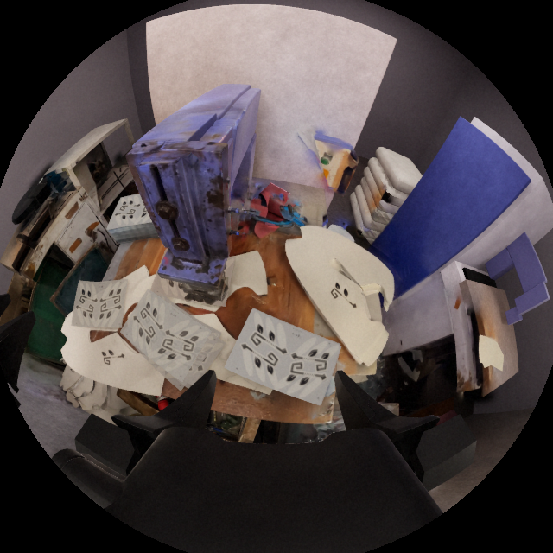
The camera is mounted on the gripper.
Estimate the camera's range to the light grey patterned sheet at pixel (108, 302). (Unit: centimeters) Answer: 40.0 cm
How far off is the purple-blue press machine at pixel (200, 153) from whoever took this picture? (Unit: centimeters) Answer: 16.9 cm
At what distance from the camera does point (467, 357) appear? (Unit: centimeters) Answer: 61.2 cm
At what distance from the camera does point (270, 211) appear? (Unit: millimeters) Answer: 542 mm
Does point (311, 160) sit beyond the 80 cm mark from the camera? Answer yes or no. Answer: no
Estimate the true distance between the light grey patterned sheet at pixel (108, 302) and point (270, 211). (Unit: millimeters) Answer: 524 mm
